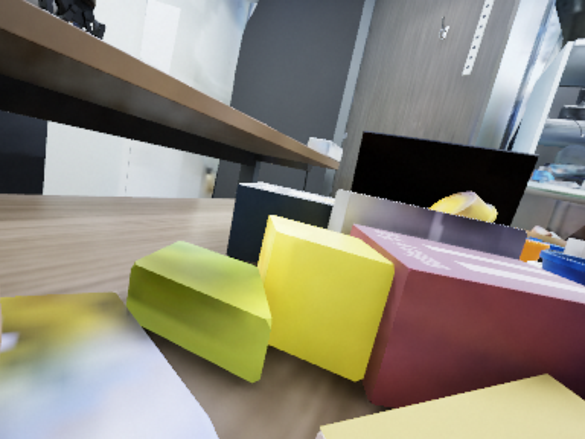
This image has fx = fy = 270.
Q1. Along the viewing direction, how far away is the yellow toy brick near x=348, y=278? Answer in a sentence.
A1. The yellow toy brick near x=348, y=278 lies at roughly 0.081 m from the camera.

Q2. How far off is the lime toy brick near x=194, y=290 from whoever took this picture? Answer in a sentence.
A2. Looking through the camera, the lime toy brick near x=194, y=290 is about 0.078 m away.

Q3. How far is the point at x=115, y=349 from me, looking through this camera? Answer in a sentence.
A3. The point at x=115, y=349 has a depth from the camera of 0.070 m.

Q4. How far is the point at x=201, y=104 from me, looking through this camera? Answer in a sentence.
A4. In this image, the depth of the point at x=201, y=104 is roughly 0.341 m.

Q5. Estimate the distance that separates the lime toy brick near x=194, y=290 and the point at x=38, y=301. Answer in a sentence.
A5. A straight line from the lime toy brick near x=194, y=290 to the point at x=38, y=301 would be 0.048 m long.

Q6. Judge whether the point at x=436, y=282 lies more than 0.03 m away from the camera. True or false?
A6. true

Q7. In terms of distance from the camera, by what margin does the point at x=183, y=246 exceed the point at x=313, y=365? Answer in a sentence.
A7. The depth of the point at x=183, y=246 exceeds that of the point at x=313, y=365 by 0.026 m.

Q8. The point at x=38, y=301 vs the point at x=47, y=238: is the first one nearer the camera? True or false?
A8. true

